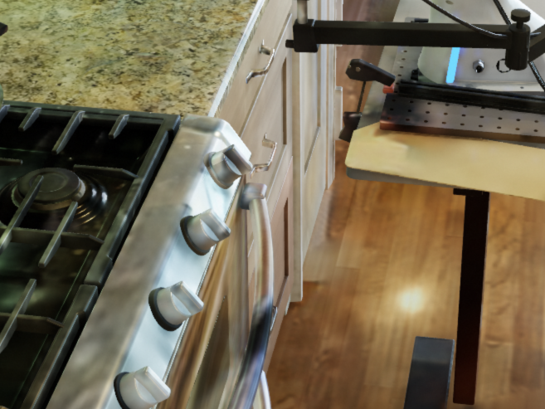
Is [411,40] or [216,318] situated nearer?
[411,40]

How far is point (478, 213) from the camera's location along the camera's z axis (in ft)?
8.13

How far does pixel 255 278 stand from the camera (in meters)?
1.80

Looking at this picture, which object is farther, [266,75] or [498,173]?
[266,75]

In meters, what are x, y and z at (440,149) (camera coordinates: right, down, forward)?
(0.228, -0.074, 2.000)

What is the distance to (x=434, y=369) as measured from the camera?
2785mm

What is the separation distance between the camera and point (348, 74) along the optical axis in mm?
2101

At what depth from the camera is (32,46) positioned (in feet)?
7.00

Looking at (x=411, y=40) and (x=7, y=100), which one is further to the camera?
(x=7, y=100)

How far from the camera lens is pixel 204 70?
6.785 ft

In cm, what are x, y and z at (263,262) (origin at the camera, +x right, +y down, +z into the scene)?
(-1.1, 7.1, 181.6)

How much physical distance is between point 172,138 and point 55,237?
279 mm

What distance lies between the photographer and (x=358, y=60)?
2.09 m

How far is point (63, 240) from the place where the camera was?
5.555 feet

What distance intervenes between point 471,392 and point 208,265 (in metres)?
1.05

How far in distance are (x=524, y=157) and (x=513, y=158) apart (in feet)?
0.05

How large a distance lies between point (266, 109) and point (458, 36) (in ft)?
2.98

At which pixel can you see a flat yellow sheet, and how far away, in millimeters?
[418,151], 1997 millimeters
